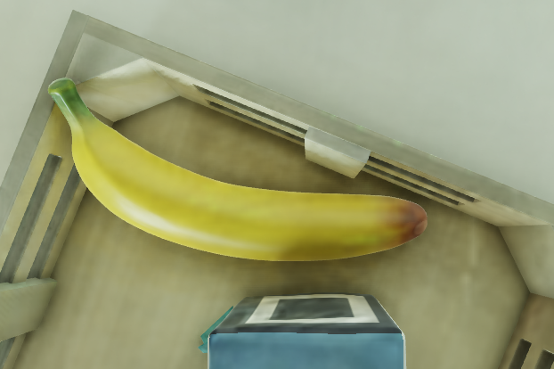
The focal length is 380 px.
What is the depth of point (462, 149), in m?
0.228
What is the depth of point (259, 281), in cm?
22.4
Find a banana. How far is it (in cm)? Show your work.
Location: (346, 233)
Opposite edges: (72, 142), (376, 252)
Apparent span = √((376 - 72)² + (252 - 142)²) = 323 px
Actual span ≈ 15.3 cm
Depth = focal length × actual span / apparent span = 380 × 15.3 / 323 = 18.0 cm
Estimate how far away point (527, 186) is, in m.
0.227
